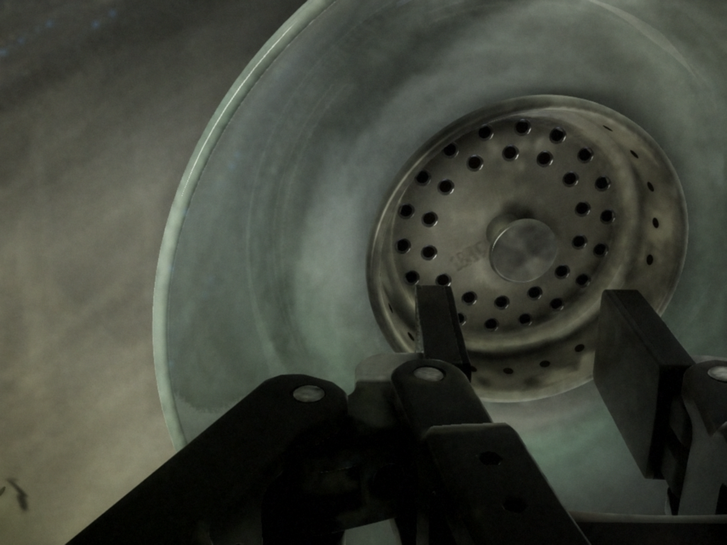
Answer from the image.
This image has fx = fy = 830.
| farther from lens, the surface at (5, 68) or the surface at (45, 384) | The surface at (45, 384) |
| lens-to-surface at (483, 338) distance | 9.4in |
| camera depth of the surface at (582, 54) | 8.4in |
